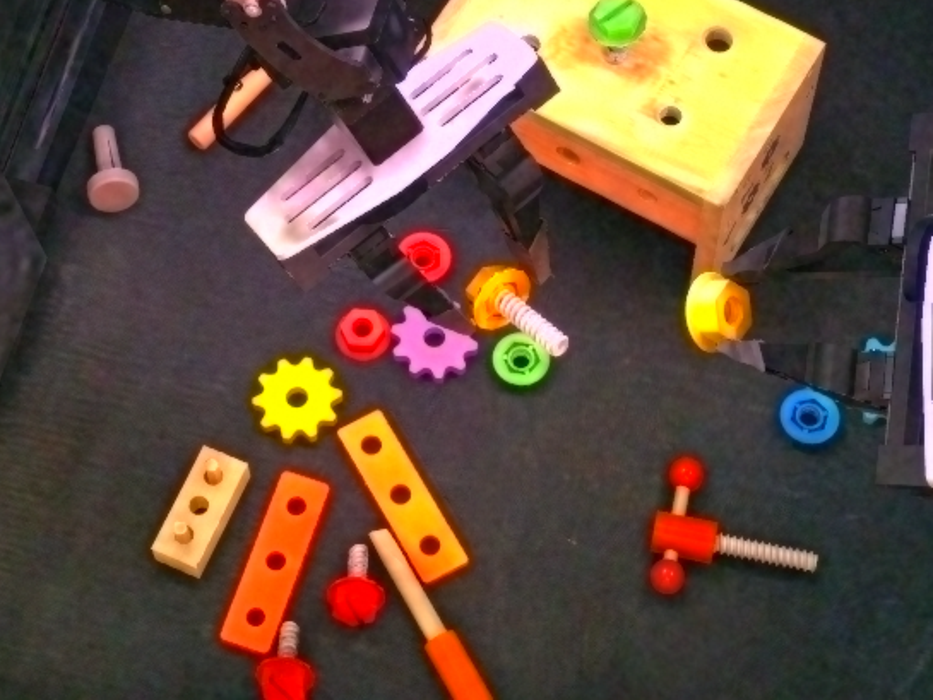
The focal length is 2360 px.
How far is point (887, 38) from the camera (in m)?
1.520
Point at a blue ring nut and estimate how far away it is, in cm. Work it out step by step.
Position in the image: (815, 401)
Opposite edges: (781, 415), (838, 415)
Apparent size = 838 - 781 = 57 px
Actual size: about 3.4 cm
Depth = focal length * actual size / apparent size = 2360 * 3.4 / 57 = 140.8 cm
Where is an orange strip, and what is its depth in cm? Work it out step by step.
Position in the image: (427, 524)
Opposite edges: (357, 419), (447, 574)
Apparent size = sqrt((447 - 357)^2 + (574 - 419)^2) = 179 px
Actual size: about 11.1 cm
Depth = focal length * actual size / apparent size = 2360 * 11.1 / 179 = 146.3 cm
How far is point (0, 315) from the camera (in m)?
1.439
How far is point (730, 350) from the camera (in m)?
0.983
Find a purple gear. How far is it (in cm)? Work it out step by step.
Position in the image: (449, 350)
Opposite edges: (390, 331), (465, 366)
Apparent size = sqrt((465 - 390)^2 + (366 - 331)^2) = 83 px
Actual size: about 5.1 cm
Depth = focal length * actual size / apparent size = 2360 * 5.1 / 83 = 145.0 cm
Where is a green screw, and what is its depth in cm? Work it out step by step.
Position in the image: (629, 17)
Opposite edges: (600, 43), (636, 0)
Apparent size = sqrt((636 - 600)^2 + (43 - 0)^2) = 56 px
Actual size: about 3.1 cm
Depth = focal length * actual size / apparent size = 2360 * 3.1 / 56 = 130.6 cm
